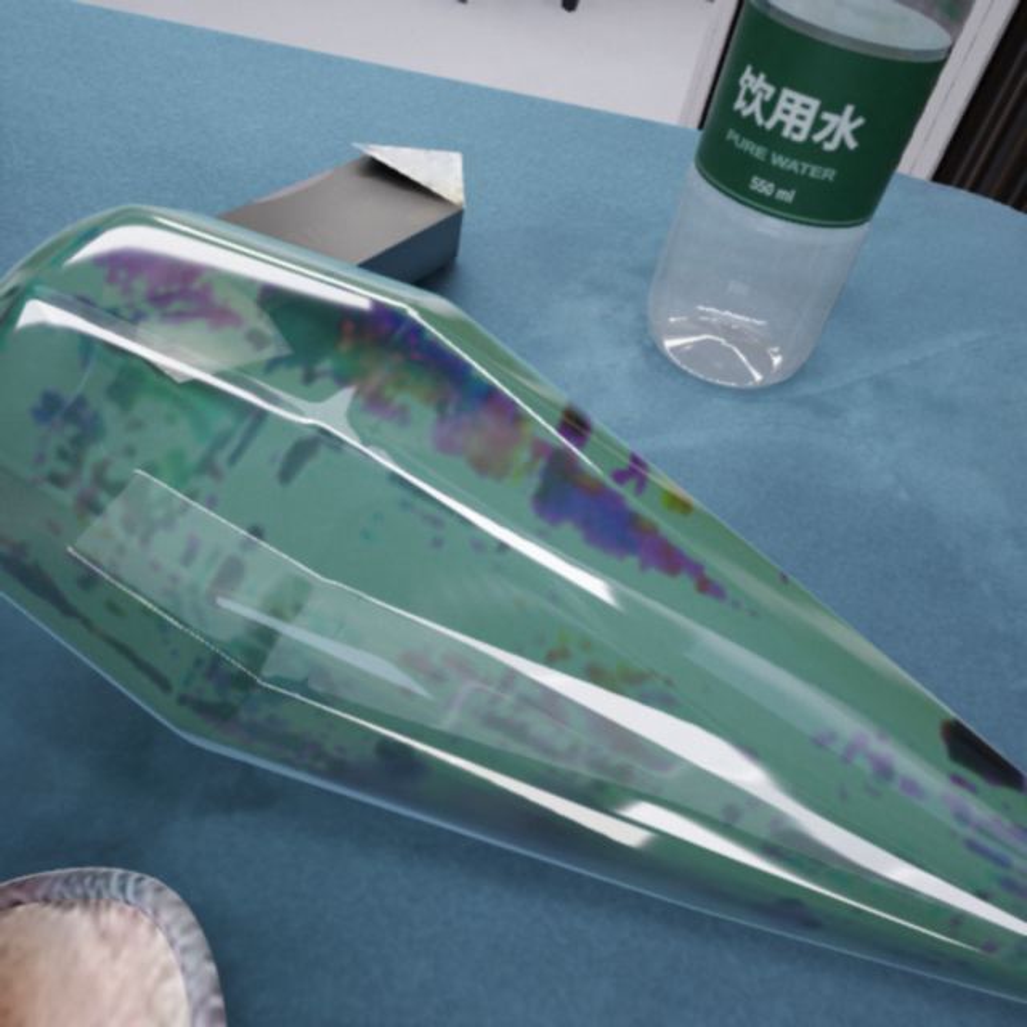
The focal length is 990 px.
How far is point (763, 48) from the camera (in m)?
0.286
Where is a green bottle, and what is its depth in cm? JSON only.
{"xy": [324, 459], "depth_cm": 15.2}
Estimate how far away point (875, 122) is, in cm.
28.7
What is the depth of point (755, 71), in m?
0.291
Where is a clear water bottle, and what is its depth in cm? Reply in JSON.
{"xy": [772, 190], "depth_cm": 30.2}
